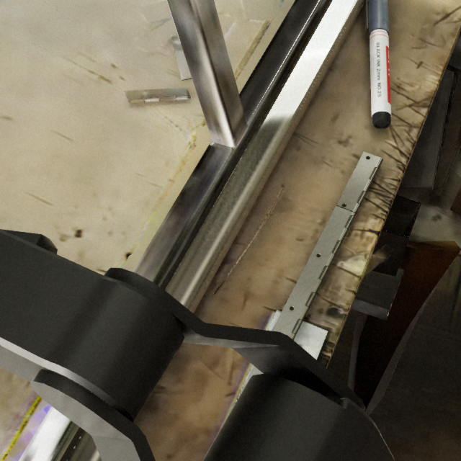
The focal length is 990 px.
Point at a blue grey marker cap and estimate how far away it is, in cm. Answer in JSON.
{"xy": [375, 14], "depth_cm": 87.7}
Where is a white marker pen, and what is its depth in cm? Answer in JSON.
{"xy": [383, 122], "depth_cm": 83.1}
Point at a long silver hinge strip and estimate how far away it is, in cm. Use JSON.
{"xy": [312, 284], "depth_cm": 76.6}
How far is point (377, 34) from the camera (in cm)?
86.6
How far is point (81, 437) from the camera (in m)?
0.69
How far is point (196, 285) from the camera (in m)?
0.74
